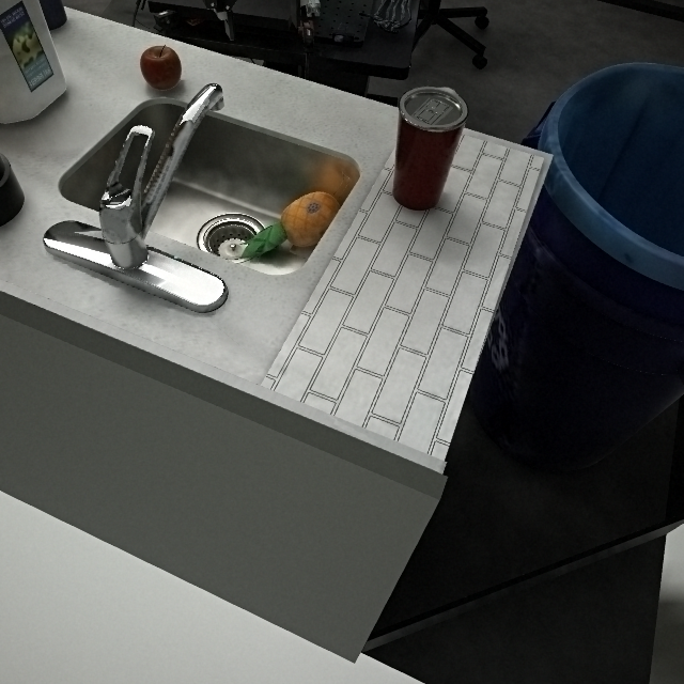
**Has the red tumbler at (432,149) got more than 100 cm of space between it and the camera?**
No.

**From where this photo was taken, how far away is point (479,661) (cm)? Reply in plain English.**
Roughly 133.9 cm.

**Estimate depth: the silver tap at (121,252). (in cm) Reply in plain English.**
Around 72.9 cm.

